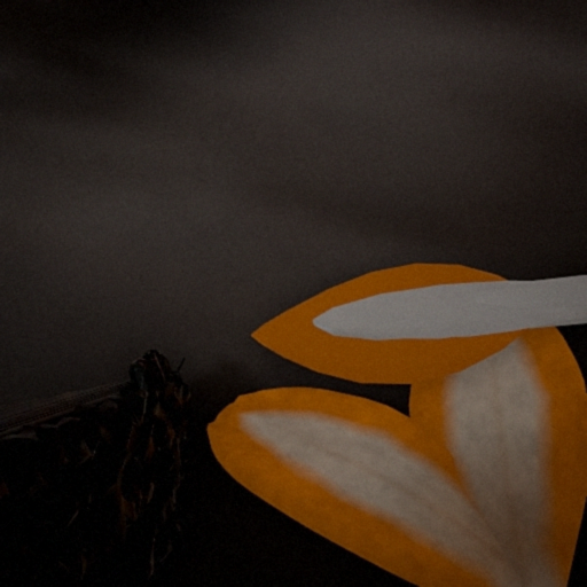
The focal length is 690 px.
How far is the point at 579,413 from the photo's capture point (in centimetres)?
8.1

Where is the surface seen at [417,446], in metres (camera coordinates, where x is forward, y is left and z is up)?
(0.087, -0.016, -0.019)

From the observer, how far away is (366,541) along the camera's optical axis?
0.239ft

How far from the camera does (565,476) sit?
0.078m

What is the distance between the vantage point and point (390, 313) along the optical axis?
0.095m

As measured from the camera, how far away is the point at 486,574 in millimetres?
75

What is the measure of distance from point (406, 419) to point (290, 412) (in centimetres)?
1.5

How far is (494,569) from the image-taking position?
0.249ft

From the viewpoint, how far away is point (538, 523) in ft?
0.255

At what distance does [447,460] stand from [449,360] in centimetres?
1.3

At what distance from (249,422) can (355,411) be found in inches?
0.56

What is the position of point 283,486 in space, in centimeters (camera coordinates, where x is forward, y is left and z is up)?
(7.8, 0.1, -2.2)

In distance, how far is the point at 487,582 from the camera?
7.5 cm

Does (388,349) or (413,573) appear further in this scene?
(388,349)

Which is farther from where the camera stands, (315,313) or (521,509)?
(315,313)
